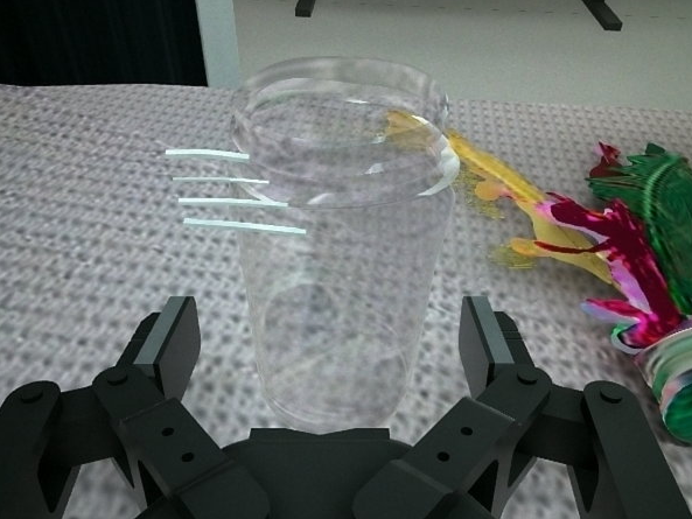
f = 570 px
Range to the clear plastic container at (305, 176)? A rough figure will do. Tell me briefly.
Close to 13 cm.

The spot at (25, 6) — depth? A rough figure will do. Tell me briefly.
Around 47 cm.

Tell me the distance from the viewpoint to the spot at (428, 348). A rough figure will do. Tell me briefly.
About 23 cm from the camera.

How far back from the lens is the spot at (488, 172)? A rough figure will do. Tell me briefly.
About 31 cm.

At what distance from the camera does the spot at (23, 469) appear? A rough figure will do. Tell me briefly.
The camera is 12 cm from the spot at (23, 469).

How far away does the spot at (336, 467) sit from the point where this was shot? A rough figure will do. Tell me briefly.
Somewhere near 12 cm.

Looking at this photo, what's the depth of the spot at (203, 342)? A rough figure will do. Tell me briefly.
The spot at (203, 342) sits about 23 cm away.

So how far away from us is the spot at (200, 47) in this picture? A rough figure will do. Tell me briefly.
It's roughly 62 cm from the lens.

